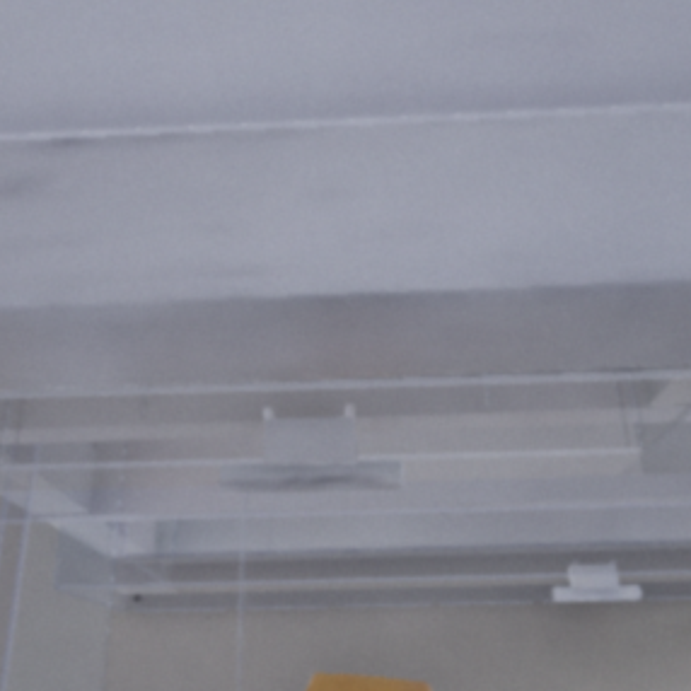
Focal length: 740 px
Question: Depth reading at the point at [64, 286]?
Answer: approx. 69 millimeters

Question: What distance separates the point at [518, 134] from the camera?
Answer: approx. 76 millimeters

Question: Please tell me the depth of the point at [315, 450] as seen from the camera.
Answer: approx. 115 millimeters

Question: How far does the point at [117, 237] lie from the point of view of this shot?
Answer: approx. 71 millimeters

